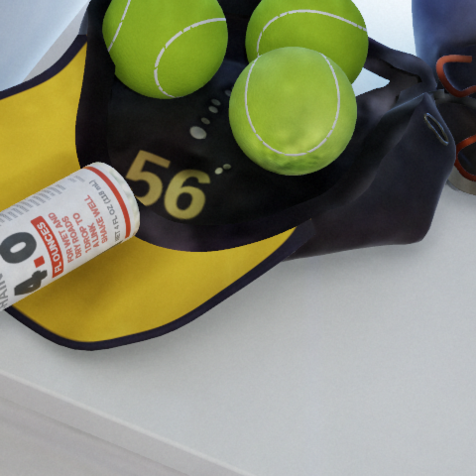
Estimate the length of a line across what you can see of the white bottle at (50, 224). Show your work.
Real span: about 4.0 cm
Opposite edges: (34, 194), (75, 268)
Span in pixels = sqrt((75 - 34)^2 + (268 - 194)^2) = 85 px
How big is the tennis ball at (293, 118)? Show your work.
Real span: about 6.4 cm
Opposite edges: (293, 46), (293, 175)
Span in pixels = 175 - 46 = 129 px
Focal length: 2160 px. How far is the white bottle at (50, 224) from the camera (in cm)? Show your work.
Distance = focal length * real span / span in pixels = 2160 * 4.0 / 85 = 101.6 cm
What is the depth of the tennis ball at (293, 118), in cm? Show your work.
Distance = focal length * real span / span in pixels = 2160 * 6.4 / 129 = 107.2 cm
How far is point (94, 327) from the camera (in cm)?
101.2
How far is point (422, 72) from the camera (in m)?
1.15
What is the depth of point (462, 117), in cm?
114.5
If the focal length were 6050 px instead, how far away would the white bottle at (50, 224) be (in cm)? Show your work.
Distance = focal length * real span / span in pixels = 6050 * 4.0 / 85 = 284.7 cm
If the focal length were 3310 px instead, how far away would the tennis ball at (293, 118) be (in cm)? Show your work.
Distance = focal length * real span / span in pixels = 3310 * 6.4 / 129 = 164.2 cm
